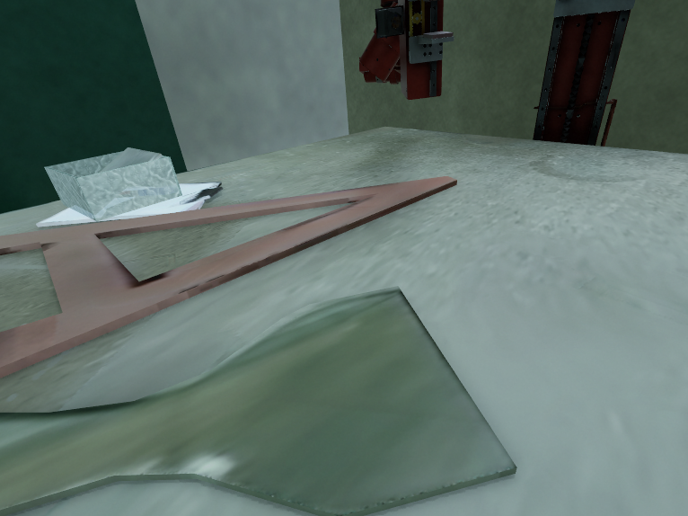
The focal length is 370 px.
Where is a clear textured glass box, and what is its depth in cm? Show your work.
Position in the image: (158, 185)
Endpoints: (59, 196), (174, 172)
Size in the image = √((174 - 59)² + (196 - 172)²) = 117 px
True size ≈ 18.5 cm
Depth = focal length · true size / size in the image = 370 · 18.5 / 117 = 58.5 cm
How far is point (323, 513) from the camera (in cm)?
17.1
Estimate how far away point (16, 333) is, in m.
0.302
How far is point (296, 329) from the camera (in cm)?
28.7
